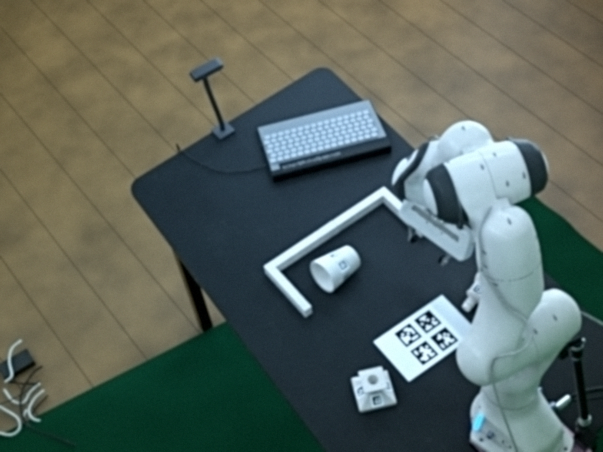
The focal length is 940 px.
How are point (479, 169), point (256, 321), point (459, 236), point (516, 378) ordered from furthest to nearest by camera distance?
point (256, 321) → point (459, 236) → point (516, 378) → point (479, 169)

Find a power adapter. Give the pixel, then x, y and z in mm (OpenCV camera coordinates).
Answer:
(27, 360), at (-904, 444, 3091)

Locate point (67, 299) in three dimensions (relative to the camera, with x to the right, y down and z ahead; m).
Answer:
(-0.814, 0.255, 3.258)

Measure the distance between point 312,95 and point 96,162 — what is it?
4.053 ft

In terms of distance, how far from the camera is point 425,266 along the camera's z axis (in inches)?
91.78

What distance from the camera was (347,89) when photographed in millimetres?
2719

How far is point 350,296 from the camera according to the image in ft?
7.54

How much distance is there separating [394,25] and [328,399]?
2209 mm

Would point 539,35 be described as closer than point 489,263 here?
No

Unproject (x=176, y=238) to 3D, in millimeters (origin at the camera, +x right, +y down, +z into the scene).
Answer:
(-326, 32, 2452)

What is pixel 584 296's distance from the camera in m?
3.07

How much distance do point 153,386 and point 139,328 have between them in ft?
0.80

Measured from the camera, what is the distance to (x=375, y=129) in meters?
2.58

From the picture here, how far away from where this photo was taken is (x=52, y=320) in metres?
3.21

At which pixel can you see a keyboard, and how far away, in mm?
(346,141), 2559 mm

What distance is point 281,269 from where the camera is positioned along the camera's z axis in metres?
2.36

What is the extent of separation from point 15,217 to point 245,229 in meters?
1.40

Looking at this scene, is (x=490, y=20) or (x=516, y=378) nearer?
(x=516, y=378)

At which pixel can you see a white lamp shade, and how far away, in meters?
(331,273), 2.254 meters

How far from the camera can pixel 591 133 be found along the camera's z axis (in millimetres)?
3494
